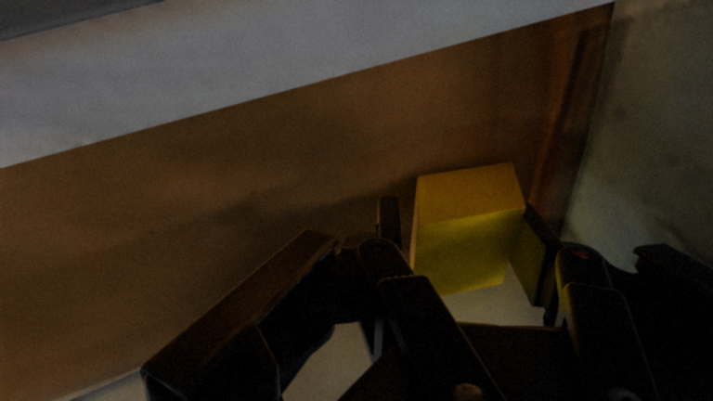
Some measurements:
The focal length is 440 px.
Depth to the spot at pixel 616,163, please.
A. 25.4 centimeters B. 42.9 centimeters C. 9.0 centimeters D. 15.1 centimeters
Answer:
D
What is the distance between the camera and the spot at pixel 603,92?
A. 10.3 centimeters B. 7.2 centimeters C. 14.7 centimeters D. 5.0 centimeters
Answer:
C
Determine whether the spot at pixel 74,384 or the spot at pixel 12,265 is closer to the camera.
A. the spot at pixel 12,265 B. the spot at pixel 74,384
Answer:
A
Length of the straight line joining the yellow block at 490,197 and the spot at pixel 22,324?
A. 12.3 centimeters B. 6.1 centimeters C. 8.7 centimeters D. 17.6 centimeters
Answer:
D
